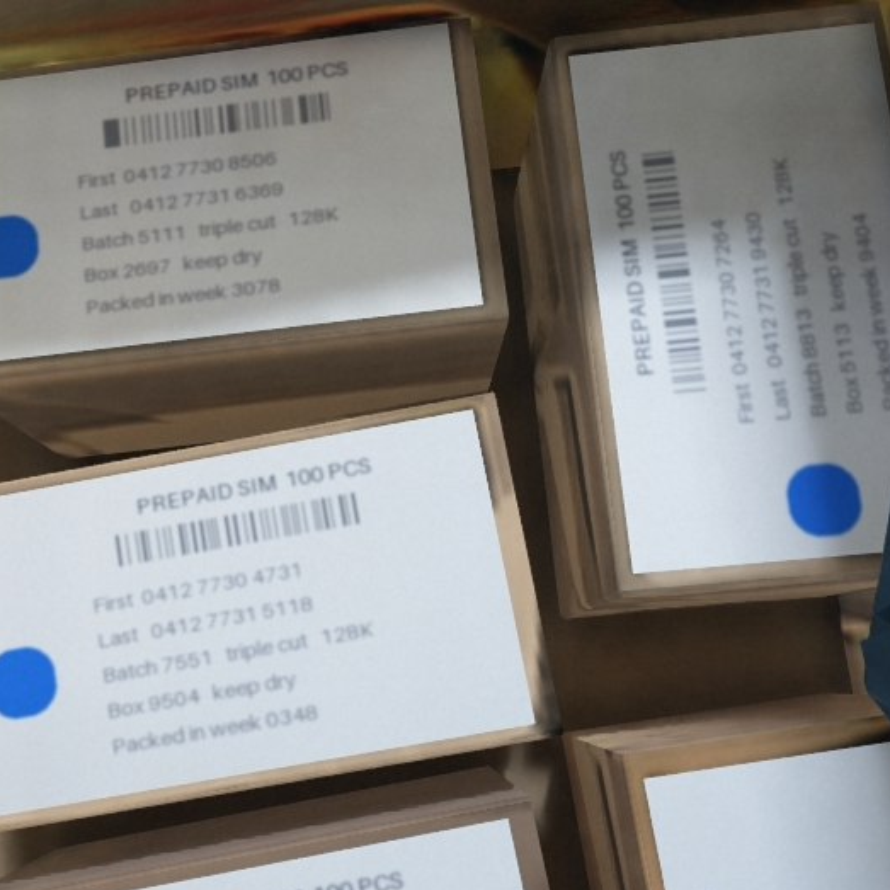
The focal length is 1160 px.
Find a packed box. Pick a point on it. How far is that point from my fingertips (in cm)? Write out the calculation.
Where the fingertips would meet: pixel (353, 544), depth ≈ 7.5 cm
Packed box: pixel (155, 608), depth ≈ 16.1 cm
Forward = object depth - fingertip depth = 16.1 - 7.5 = 8.6 cm
Right of the fingertips ≈ -2.5 cm
Down from the fingertips ≈ 1.3 cm
Straight-line distance = sqrt(forward^2 + right^2 + down^2) = sqrt(8.6^2 + (-2.5)^2 + 1.3^2) = 9.0 cm
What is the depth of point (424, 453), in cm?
16.2
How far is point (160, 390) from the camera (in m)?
0.18
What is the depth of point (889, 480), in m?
0.16
